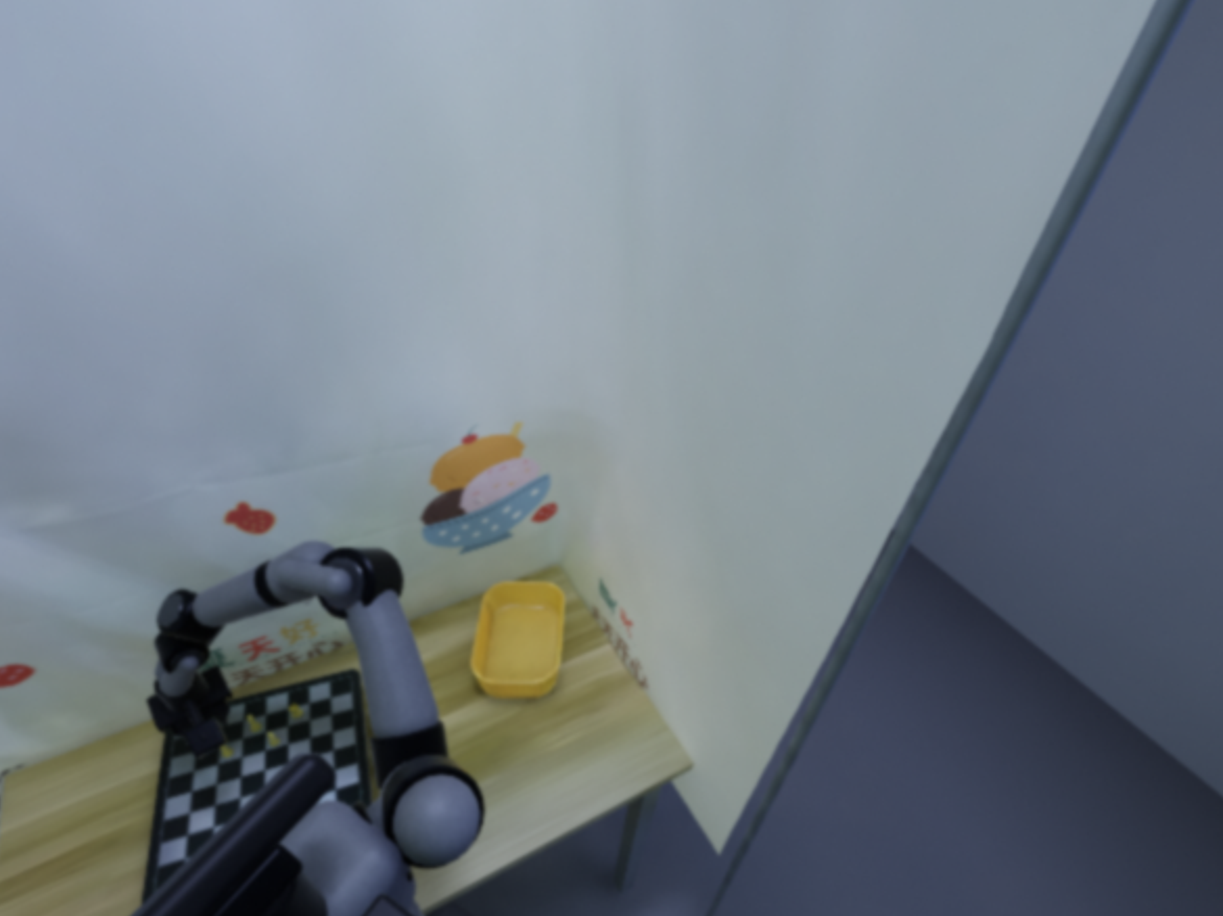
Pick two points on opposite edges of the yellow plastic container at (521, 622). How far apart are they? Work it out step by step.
Actual size ~ 17.9 cm
Opposite edges: (474, 636), (562, 643)
Size in pixels = sqrt((562 - 474)**2 + (643 - 636)**2) = 88 px
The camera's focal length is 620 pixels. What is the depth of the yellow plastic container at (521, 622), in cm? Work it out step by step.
Depth = focal length * actual size / size in pixels = 620 * 17.9 / 88 = 126.1 cm
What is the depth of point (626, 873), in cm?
151.7
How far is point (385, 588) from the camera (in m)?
0.767
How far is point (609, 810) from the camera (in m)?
1.058
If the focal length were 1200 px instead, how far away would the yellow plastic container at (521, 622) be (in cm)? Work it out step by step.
Depth = focal length * actual size / size in pixels = 1200 * 17.9 / 88 = 244.1 cm
